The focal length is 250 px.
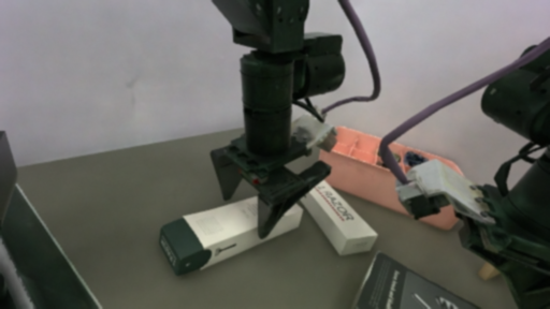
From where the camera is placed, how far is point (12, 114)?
415 mm

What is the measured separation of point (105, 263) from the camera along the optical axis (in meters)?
0.28

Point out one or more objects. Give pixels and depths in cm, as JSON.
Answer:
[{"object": "white razor box", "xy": [351, 238], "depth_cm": 35.0}]

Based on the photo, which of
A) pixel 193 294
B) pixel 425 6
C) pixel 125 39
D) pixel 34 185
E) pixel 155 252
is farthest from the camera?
pixel 425 6

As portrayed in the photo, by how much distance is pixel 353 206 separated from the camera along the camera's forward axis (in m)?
0.50

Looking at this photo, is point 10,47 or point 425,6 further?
point 425,6

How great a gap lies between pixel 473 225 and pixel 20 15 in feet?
2.13

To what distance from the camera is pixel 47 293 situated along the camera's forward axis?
9.70 inches

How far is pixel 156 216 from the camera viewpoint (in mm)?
359

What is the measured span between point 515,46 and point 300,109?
0.55 metres

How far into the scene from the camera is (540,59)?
21.3 cm

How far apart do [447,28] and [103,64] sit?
76.8 cm

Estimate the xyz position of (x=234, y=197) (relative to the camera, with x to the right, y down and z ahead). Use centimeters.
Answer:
(-7.1, 7.7, 44.0)

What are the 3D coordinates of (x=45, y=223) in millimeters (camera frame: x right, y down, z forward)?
(-283, 86, 307)

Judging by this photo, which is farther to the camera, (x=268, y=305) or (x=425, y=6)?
(x=425, y=6)

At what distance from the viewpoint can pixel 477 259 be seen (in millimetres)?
426

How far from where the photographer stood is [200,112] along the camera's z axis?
0.73 meters

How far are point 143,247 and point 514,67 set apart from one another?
1.281 ft
